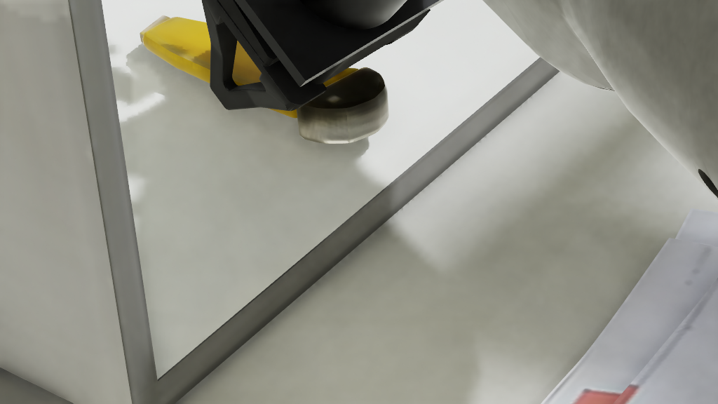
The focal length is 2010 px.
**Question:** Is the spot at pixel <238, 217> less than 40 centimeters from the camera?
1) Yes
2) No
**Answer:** 2

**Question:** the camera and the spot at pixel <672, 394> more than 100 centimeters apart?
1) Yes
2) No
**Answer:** 2

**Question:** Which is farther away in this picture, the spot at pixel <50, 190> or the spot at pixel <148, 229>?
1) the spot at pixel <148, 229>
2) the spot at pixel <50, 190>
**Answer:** 1

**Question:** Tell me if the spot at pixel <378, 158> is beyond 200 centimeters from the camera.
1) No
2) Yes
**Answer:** 1

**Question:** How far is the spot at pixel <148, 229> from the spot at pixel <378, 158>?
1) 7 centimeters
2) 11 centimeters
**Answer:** 2

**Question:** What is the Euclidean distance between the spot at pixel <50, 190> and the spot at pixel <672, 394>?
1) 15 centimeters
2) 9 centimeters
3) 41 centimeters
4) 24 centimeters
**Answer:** 4

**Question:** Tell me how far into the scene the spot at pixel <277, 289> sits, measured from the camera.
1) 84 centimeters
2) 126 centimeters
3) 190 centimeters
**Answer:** 1

